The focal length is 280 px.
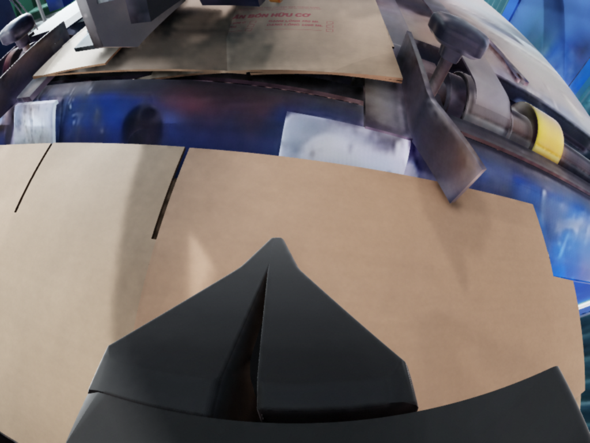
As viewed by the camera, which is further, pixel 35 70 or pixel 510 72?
pixel 510 72

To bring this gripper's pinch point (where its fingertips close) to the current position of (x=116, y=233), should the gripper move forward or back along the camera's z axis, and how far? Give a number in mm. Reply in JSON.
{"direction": "forward", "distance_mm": 51}

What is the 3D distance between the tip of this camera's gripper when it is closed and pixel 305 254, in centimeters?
6.0

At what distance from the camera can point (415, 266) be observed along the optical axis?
0.165 meters

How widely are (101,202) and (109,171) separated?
29 mm

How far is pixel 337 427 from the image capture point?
0.023 metres

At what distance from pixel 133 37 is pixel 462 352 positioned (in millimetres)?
383

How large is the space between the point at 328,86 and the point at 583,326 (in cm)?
147.6

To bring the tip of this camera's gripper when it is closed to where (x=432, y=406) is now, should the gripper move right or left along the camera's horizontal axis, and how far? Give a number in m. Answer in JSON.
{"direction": "right", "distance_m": 0.087}

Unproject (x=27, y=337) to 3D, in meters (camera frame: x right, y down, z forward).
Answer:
(-0.181, 0.078, 0.113)

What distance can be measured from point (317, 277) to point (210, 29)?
0.334 metres

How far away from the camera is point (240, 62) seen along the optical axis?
250mm

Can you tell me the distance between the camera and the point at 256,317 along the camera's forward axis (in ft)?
0.170

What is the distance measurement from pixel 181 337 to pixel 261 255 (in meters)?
0.043

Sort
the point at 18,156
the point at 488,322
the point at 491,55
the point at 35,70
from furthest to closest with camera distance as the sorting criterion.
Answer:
the point at 491,55, the point at 35,70, the point at 18,156, the point at 488,322

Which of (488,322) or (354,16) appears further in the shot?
(354,16)

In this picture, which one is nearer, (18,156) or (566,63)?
(18,156)

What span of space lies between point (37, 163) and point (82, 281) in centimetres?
14.4

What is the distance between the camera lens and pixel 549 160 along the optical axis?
26.9 centimetres

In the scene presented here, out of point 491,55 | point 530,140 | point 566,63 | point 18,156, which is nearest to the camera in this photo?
point 18,156

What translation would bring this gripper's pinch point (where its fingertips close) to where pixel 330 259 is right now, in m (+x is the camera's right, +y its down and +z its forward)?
(0.028, 0.011, 0.057)

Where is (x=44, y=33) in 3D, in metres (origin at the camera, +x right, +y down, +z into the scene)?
(-0.596, -0.448, 0.354)

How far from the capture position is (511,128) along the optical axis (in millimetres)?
327

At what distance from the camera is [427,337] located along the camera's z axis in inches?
5.62

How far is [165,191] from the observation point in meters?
0.174

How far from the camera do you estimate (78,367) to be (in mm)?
113

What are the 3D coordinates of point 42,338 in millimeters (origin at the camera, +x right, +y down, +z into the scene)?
(-164, 76, 115)
